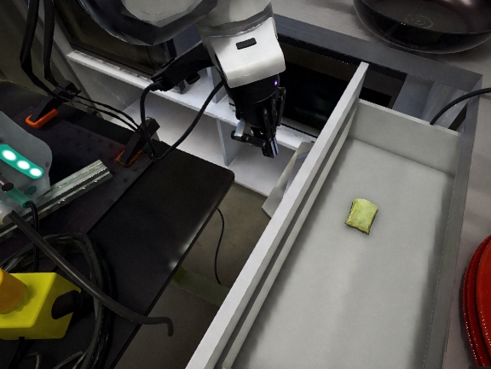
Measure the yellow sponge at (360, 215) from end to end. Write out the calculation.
True span ≈ 6.3 cm
Opposite edges: (356, 228), (367, 200)
Span in the image = sqrt((367 - 356)^2 + (228 - 200)^2) = 30 px
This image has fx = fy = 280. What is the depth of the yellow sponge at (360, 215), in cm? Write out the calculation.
Depth = focal length * true span / span in the image = 280 * 6.3 / 30 = 58.8 cm
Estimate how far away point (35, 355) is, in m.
0.333
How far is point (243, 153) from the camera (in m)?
1.410
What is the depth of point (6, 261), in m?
0.379
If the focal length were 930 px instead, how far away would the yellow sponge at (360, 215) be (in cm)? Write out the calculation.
Depth = focal length * true span / span in the image = 930 * 6.3 / 30 = 195.3 cm
